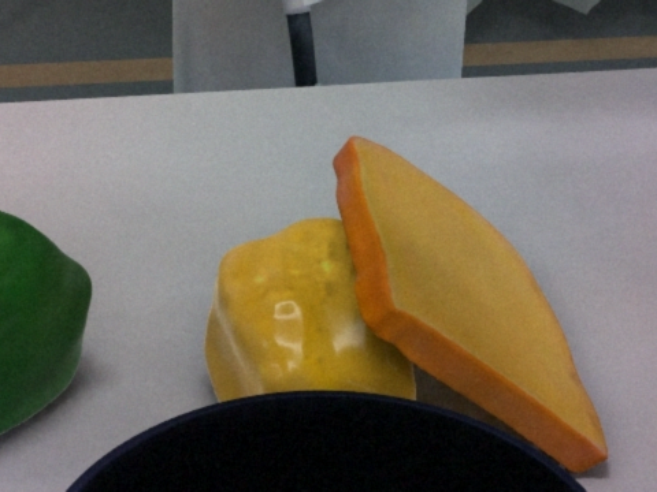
In this image, the depth of pixel (2,489) is roughly 72.6 cm.
The camera sees pixel (374,220) at a depth of 74.1 cm.
From the lens, pixel (650,60) is about 257.9 cm away.
Pixel (326,398) lies at roughly 63.6 cm from the camera.
distance from pixel (33,92) to pixel (374,220) is roughly 176.6 cm
In the real scene, pixel (650,414) and pixel (2,489) are separated by 24.5 cm, point to point.
The Euclidean distance from pixel (326,398) to pixel (575,319) measures 21.5 cm.
Looking at pixel (33,92) and pixel (650,414), what sits nearer the lens is pixel (650,414).
